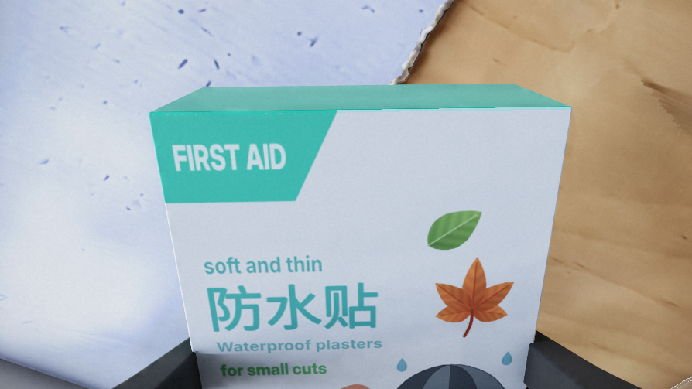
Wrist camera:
| the spot at pixel (x=53, y=294) minus the spot at pixel (x=471, y=288) depth | 0.153 m |
| point-to-point distance the spot at pixel (x=280, y=207)–the spot at pixel (x=471, y=288) | 0.038 m |
| the spot at pixel (x=251, y=339) depth (from camera) | 0.088 m |
| the spot at pixel (x=286, y=248) observed depth | 0.081 m |
